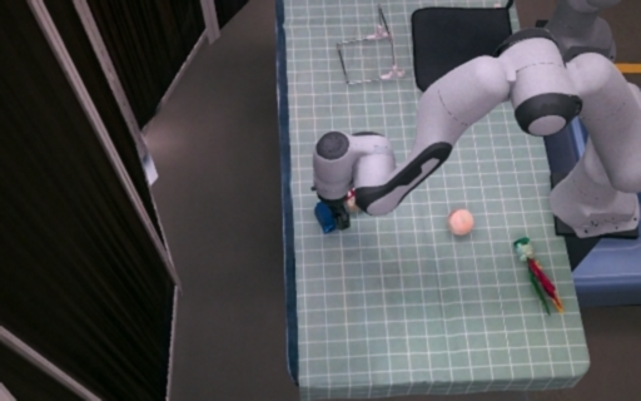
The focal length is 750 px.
> How far is it from pixel [394, 94] over to the pale pink ball at pixel [458, 221], in m? No need to be exact. Digits only.
0.4
> For pixel [389, 65] and the pale pink ball at pixel [458, 221], whose distance to the camera is larger?
pixel [389, 65]
> Give the depth of the colourful toy at pixel [521, 244] relative to the camera. Use m. No need to be exact. Digits only.
1.8
> What's the z-distance of pixel [505, 206] from the camera, in m? No need to be exact. Digits only.
1.9
> Tell me the distance from the camera to pixel [303, 92]. Use m. No need to be exact. Digits only.
2.1
> Depth-wise, pixel [566, 356] or pixel [500, 123]: which comes first?
pixel [566, 356]
